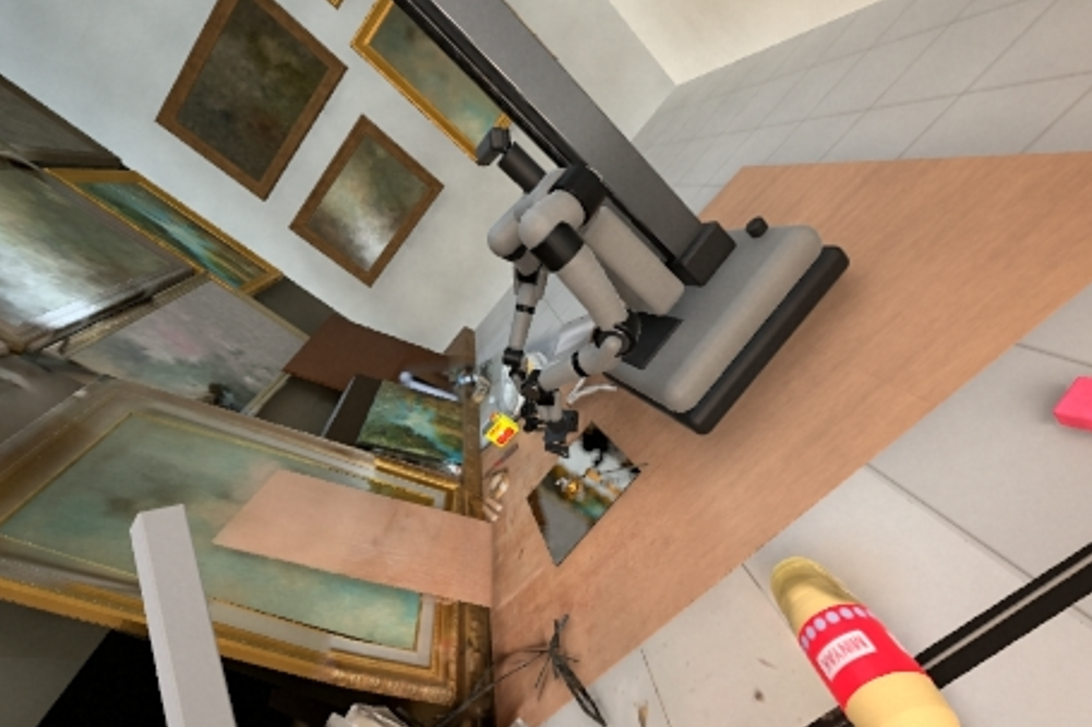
Please tell me how long the leaning plywood panel is. I need it in meters. Answer in a sentence.

In the real world, the longest dimension of the leaning plywood panel is about 0.76 m.

Is the leaning plywood panel farther from the camera than the black plastic strap @ [565, 670], or is it the other way around? Answer in a sentence.

Of the two, the leaning plywood panel and the black plastic strap @ [565, 670], the farther is the leaning plywood panel.

What is the distance between the camera and the landscape canvas painting in meters? Answer in a sentence.

Relative to the camera, the landscape canvas painting sits at a depth of 2.19 m.

Please report the distance between the lens and the mirror @ [562, 519]. I need it in meters. Answer in a sentence.

Along the camera's viewing axis, the mirror @ [562, 519] is 1.32 m out.

